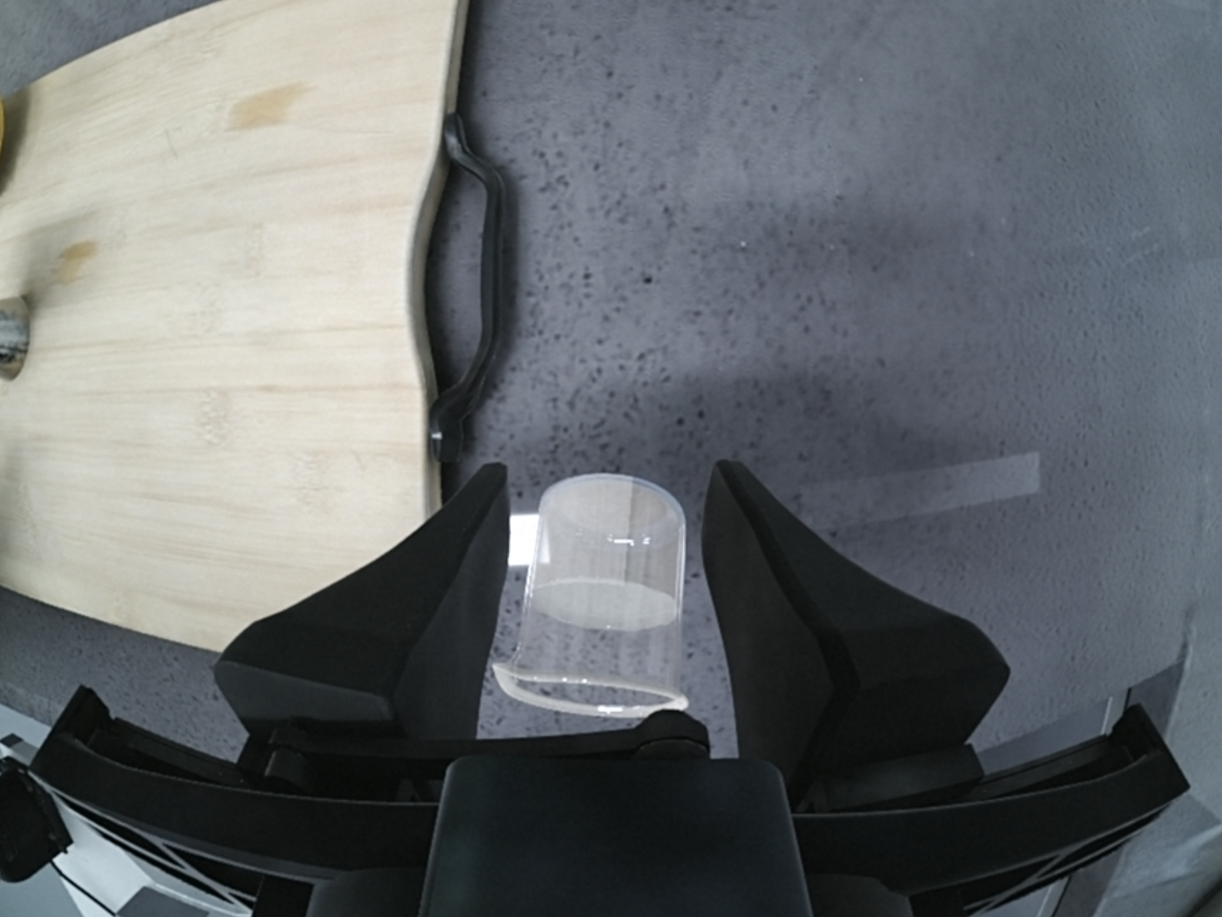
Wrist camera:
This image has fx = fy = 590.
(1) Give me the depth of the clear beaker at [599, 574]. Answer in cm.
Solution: Somewhere near 14.0 centimeters.
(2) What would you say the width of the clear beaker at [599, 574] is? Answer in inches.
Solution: About 1.6 inches across.
